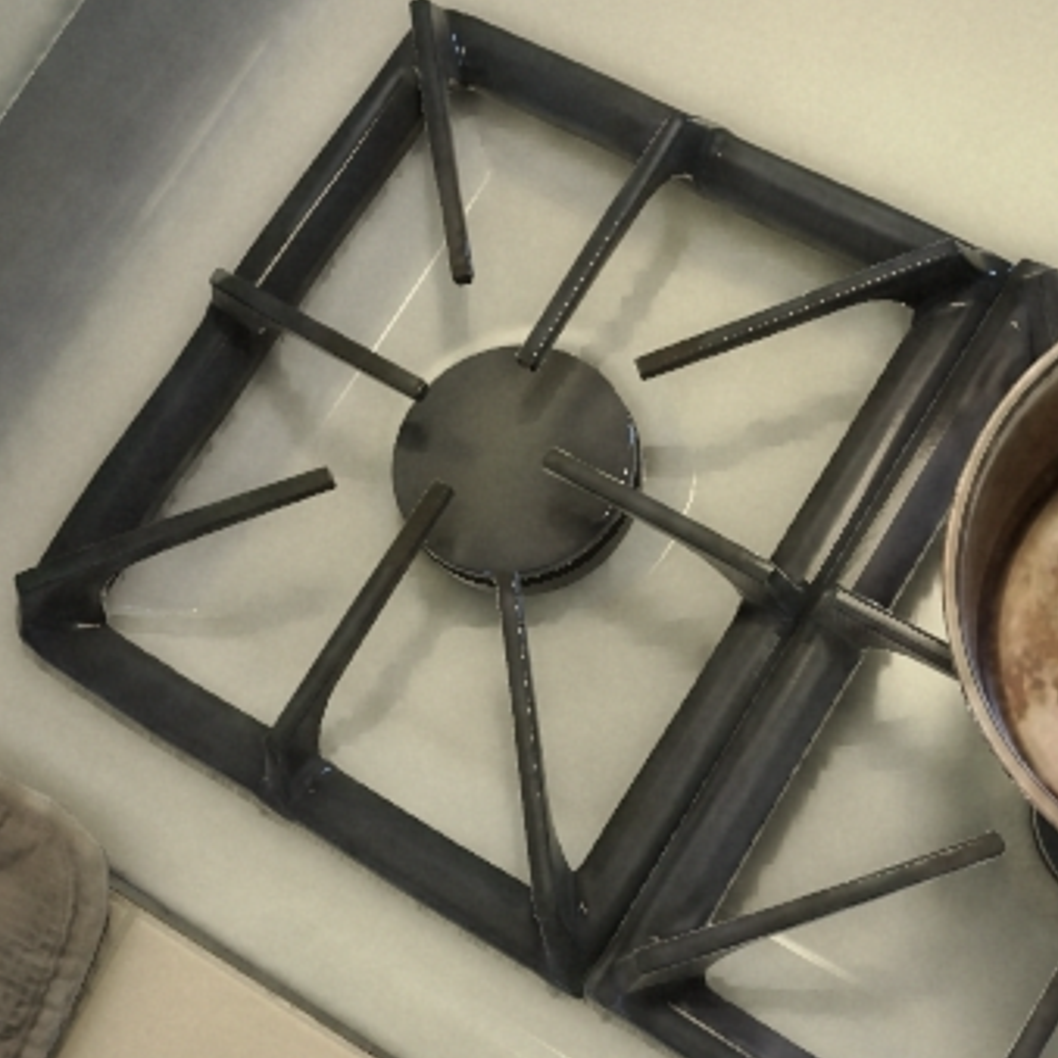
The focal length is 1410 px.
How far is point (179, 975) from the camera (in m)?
0.420
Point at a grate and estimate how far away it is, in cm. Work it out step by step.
Position in the image: (257, 313)
Edges: (280, 817), (696, 115)
Size in pixels = √((696 − 280)² + (817 − 115)²) = 816 px
Physical size ≈ 25.5 cm
Distance from the camera = focal length × physical size ÷ size in pixels = 1410 × 25.5 ÷ 816 = 44.1 cm
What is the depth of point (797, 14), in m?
0.478
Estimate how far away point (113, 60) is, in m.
0.466
